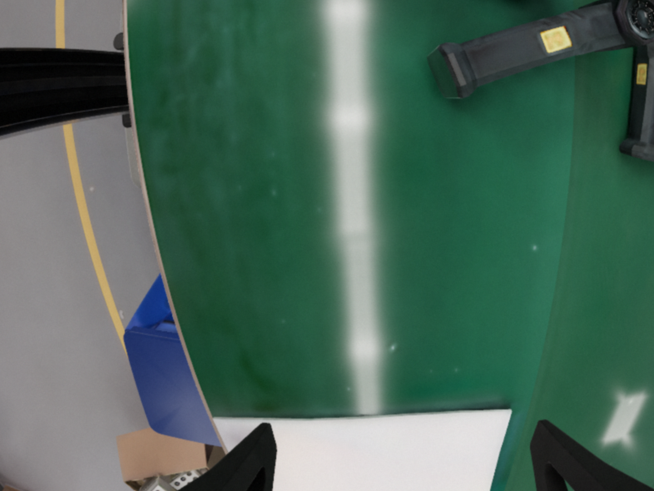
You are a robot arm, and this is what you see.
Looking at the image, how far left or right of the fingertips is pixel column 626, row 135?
Best guess: 20.6 cm right.
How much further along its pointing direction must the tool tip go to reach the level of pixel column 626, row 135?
Approximately 22.4 cm.
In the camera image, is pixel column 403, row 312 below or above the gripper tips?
In the camera image, pixel column 403, row 312 is above the gripper tips.
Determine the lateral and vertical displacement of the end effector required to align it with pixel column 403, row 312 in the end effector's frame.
Go 0.9 cm right and 7.0 cm down.
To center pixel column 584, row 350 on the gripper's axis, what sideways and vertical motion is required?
Move 21.0 cm right and 13.6 cm down.
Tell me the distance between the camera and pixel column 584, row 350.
Roughly 38.3 cm from the viewpoint.
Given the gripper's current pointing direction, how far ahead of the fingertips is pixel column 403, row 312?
Around 20.0 cm forward.
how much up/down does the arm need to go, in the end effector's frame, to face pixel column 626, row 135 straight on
Shift 9.1 cm up to line up.
